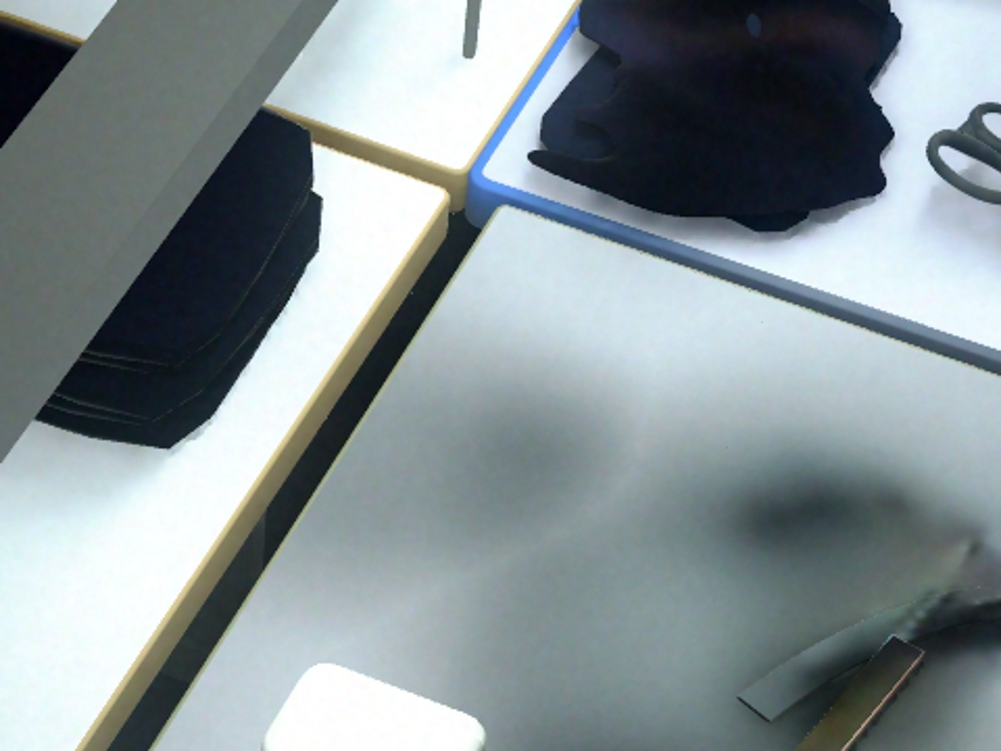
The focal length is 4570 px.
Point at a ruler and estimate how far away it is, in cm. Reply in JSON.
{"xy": [891, 674], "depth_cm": 276.1}
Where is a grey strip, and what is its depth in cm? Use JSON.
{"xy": [787, 689], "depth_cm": 274.9}
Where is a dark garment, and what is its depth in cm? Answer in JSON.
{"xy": [691, 80], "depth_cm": 309.4}
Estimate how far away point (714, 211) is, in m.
3.01
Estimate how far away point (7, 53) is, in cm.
292.7
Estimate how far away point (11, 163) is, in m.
1.86
